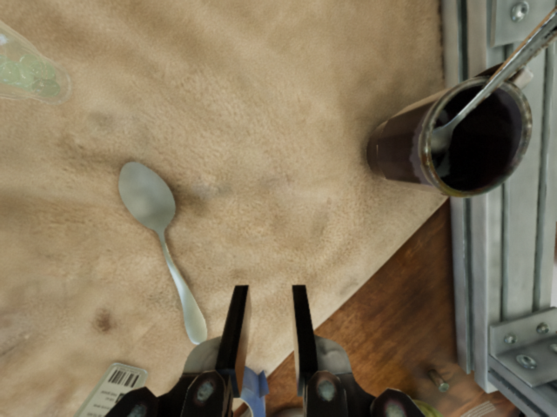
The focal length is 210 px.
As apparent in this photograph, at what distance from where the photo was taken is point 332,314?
0.825 ft

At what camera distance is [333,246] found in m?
0.235

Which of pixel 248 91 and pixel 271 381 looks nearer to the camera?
pixel 248 91

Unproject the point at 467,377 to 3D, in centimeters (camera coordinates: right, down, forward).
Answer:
(26.6, 23.8, 29.8)

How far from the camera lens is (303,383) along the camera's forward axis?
0.076 m

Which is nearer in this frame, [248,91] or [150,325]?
[248,91]

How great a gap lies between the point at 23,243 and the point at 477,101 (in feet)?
1.264

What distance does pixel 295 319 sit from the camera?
0.088 metres

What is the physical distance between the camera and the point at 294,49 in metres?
0.194

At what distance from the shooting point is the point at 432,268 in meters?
0.257

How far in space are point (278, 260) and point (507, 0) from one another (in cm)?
28.5

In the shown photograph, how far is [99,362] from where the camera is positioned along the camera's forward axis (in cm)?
23.2

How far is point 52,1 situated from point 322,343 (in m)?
0.305

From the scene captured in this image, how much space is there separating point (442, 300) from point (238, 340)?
0.976 ft

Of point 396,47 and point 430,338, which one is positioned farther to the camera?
point 430,338

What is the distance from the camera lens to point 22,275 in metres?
0.206

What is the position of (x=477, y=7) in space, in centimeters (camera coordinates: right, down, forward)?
(16.1, -16.3, 17.2)

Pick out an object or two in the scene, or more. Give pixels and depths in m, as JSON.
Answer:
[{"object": "metal spoon", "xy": [149, 185], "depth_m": 0.196}, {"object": "small clear cup", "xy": [47, 79], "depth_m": 0.158}]
